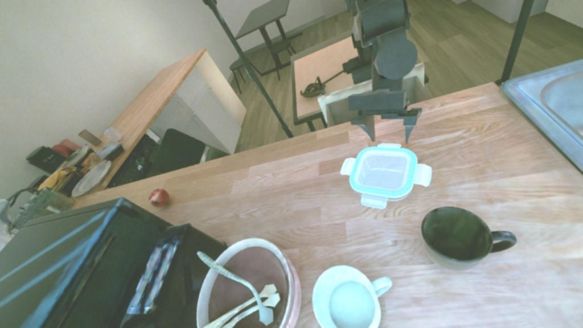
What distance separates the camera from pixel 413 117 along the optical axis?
0.39 meters

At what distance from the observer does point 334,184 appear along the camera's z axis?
1.922 ft

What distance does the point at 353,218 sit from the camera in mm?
504

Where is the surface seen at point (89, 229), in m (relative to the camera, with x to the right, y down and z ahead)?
(-0.427, 0.138, 0.465)

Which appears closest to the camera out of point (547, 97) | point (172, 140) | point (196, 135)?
point (547, 97)

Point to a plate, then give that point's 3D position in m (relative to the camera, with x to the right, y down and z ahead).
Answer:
(103, 166), at (-1.130, 0.015, 1.321)

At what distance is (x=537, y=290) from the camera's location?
1.060 feet

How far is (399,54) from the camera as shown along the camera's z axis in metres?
0.34

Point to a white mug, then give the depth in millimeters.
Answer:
[331, 296], 418 millimeters

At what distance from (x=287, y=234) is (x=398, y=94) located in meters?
0.39

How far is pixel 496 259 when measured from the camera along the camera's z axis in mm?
362

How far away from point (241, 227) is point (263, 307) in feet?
0.83

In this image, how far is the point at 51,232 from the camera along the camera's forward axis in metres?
0.52

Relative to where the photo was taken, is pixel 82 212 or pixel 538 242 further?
pixel 82 212

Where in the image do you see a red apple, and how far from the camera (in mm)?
(161, 195), 802 mm

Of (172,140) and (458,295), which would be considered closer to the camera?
(458,295)

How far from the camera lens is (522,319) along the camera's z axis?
311mm

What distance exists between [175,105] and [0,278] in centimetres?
157.6

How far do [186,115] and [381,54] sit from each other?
1.91m

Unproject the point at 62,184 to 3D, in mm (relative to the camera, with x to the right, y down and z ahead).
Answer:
(-1299, 115, 1246)

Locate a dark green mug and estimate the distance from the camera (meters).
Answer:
(453, 230), 0.384 meters
